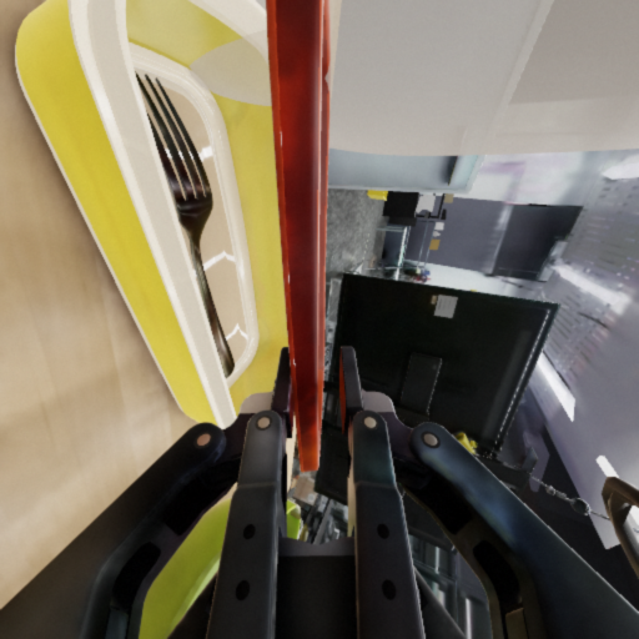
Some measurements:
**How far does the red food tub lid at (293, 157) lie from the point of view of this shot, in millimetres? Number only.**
59

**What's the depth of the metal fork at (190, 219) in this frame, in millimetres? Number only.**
139

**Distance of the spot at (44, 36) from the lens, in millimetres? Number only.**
69

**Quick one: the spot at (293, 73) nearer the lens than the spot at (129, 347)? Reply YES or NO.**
YES

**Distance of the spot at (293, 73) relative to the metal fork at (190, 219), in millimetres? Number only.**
112

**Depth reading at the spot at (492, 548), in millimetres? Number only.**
69

